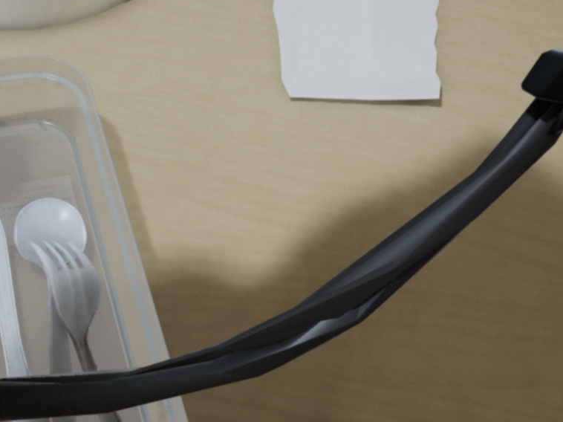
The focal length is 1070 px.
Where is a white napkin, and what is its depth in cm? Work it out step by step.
Location: (377, 10)
Endpoints: (273, 12), (435, 14)
Apparent size = √((435 - 273)² + (14 - 12)²) = 162 px
True size ≈ 11.1 cm
Depth = focal length × true size / apparent size = 1070 × 11.1 / 162 = 73.3 cm
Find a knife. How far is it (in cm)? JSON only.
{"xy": [7, 323], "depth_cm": 49.6}
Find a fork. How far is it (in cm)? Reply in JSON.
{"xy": [73, 304], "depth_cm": 49.7}
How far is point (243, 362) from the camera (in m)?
0.167
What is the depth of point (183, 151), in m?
0.601
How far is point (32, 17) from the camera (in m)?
0.643
